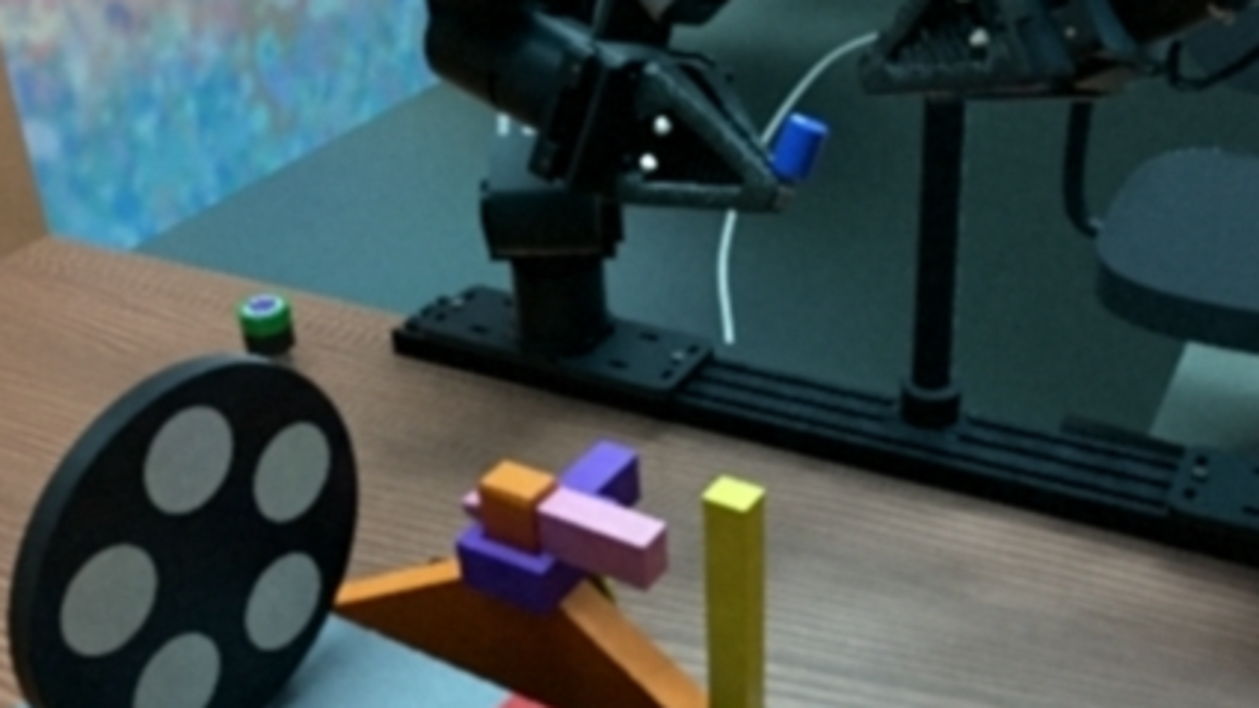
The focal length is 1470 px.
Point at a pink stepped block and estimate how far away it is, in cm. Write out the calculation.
Pixel: (620, 549)
Edge pixels: (539, 514), (669, 563)
Apparent span = √((669 - 539)² + (563 - 514)²) = 139 px
Actual span ≈ 3.9 cm
Depth = focal length · actual span / apparent span = 1470 · 3.9 / 139 = 41.2 cm
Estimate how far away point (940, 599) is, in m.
0.772
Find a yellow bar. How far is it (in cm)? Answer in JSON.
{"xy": [745, 668], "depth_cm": 37.3}
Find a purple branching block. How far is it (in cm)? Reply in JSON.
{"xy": [543, 573], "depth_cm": 41.5}
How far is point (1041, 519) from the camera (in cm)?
82.8
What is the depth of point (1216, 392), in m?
2.301
